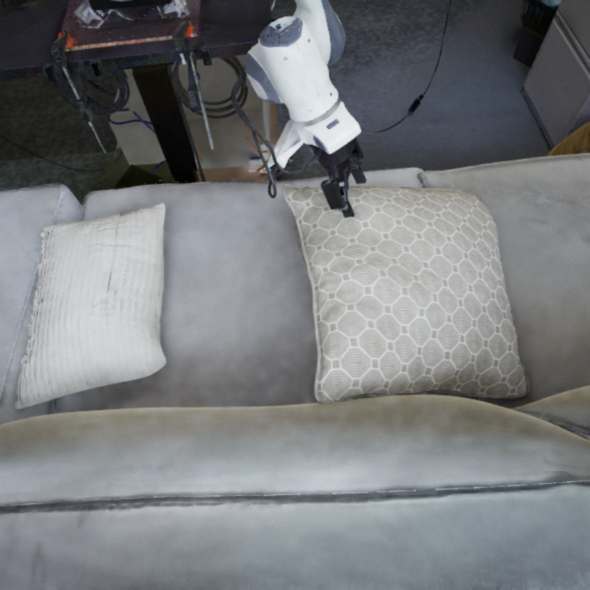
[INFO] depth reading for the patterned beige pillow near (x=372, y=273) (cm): 79
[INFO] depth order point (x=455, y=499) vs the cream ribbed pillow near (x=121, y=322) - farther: cream ribbed pillow near (x=121, y=322)
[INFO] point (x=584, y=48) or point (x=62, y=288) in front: point (x=62, y=288)
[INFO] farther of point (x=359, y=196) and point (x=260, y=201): point (x=260, y=201)
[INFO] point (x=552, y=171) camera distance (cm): 112
